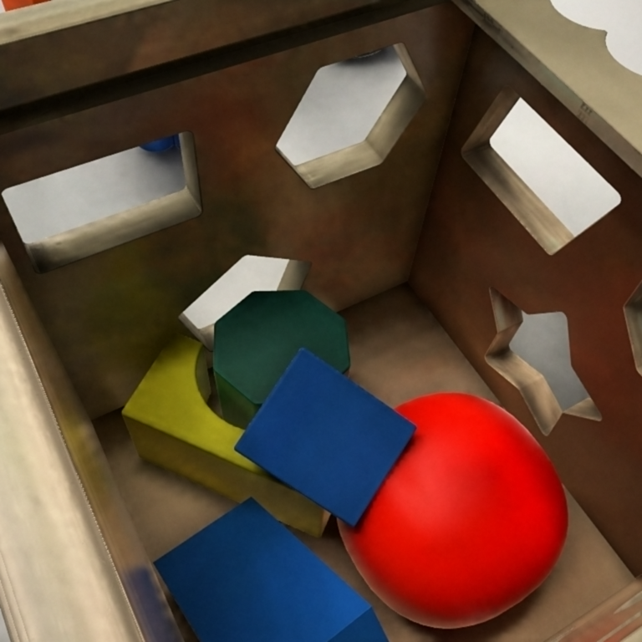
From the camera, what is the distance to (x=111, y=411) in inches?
8.74

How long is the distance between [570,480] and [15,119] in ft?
0.58

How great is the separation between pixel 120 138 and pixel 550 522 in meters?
0.13

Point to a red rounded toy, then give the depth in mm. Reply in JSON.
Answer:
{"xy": [472, 565], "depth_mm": 161}

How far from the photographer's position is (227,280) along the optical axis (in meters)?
0.27

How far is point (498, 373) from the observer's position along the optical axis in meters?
0.22

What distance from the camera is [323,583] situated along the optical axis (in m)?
0.15

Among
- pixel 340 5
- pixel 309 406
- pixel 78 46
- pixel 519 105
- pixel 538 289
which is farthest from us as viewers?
pixel 519 105

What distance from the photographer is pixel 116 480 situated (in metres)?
0.21

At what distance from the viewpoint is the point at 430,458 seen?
171 mm

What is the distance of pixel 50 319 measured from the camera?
0.573 ft

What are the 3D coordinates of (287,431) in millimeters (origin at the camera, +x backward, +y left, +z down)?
(-165, 8, 26)

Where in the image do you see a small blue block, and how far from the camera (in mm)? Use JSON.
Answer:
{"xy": [318, 445], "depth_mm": 166}

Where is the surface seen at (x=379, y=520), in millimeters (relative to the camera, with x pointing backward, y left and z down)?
(-168, -14, 48)

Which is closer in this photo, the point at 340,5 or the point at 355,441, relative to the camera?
the point at 340,5

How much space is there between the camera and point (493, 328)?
21.6 cm

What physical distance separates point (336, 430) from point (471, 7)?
0.10m

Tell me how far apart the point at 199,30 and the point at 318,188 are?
2.47 inches

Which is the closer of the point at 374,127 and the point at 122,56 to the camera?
the point at 122,56
